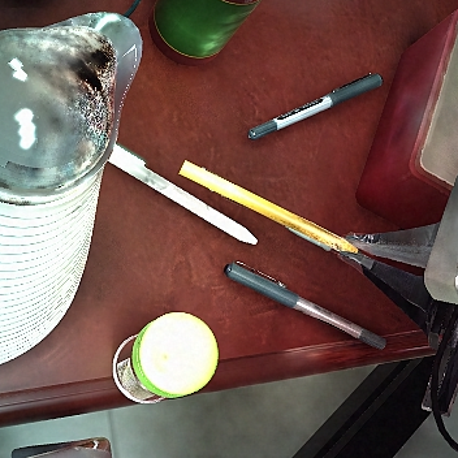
the small jar located at (159,364) how wide
In centimetres, please. A rough figure will do.
around 5 cm
Say how far the red box located at (389,173) is from the small jar located at (159,364). In centimetres, please. A rough figure will do.
around 24 cm
